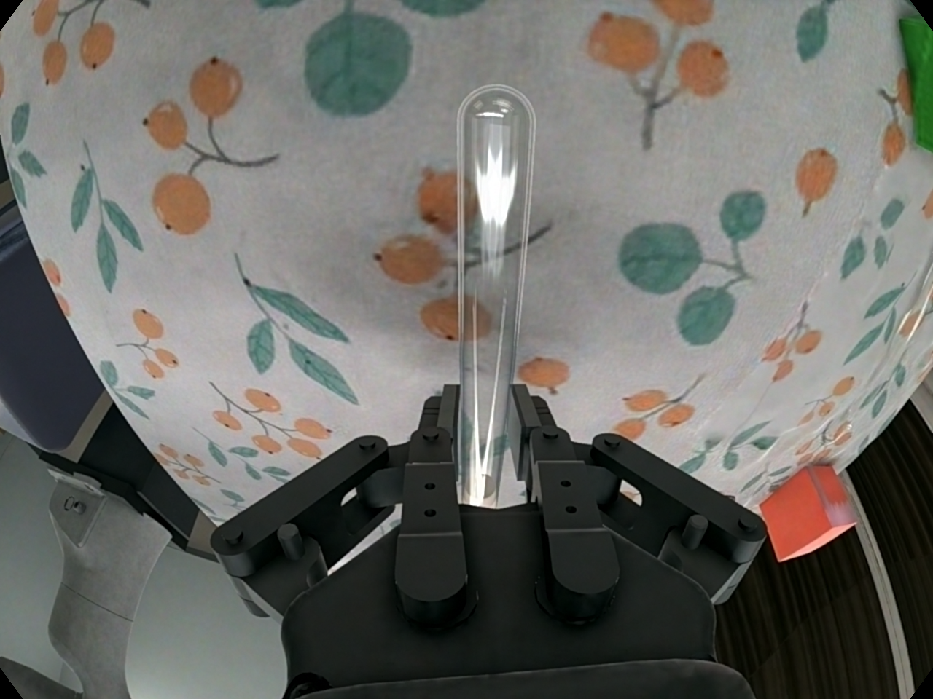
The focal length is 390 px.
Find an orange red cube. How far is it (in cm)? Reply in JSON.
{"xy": [791, 516], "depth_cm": 25.3}
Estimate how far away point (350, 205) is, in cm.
11.9
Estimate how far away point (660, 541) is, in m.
0.086
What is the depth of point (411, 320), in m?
0.155
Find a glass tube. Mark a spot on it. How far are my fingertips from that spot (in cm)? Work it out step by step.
Where the fingertips would meet: at (484, 413), depth ≈ 15.3 cm
Glass tube: at (487, 302), depth ≈ 11.0 cm
Ahead = object depth − fingertip depth = 11.0 − 15.3 = -4.3 cm
Right of the fingertips ≈ -0.1 cm
Down from the fingertips ≈ -3.9 cm
Distance = √(ahead² + right² + down²) = √((-4.3)² + (-0.1)² + (-3.9)²) = 5.8 cm
